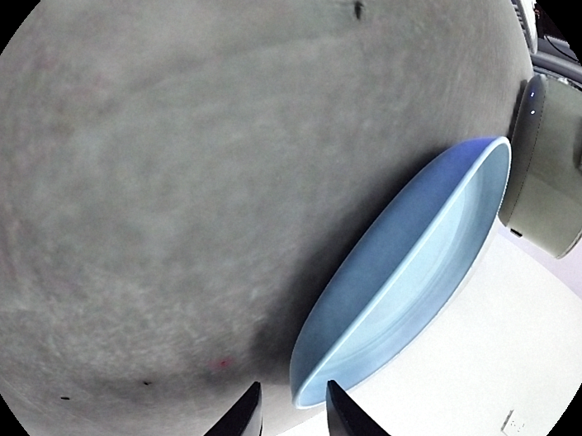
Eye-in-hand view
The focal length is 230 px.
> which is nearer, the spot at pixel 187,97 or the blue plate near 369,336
the spot at pixel 187,97
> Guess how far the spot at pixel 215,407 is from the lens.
10.8 centimetres
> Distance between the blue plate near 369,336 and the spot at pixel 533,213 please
24.2 centimetres
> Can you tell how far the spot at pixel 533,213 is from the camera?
16.0 centimetres
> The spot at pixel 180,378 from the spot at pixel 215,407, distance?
6.4 centimetres
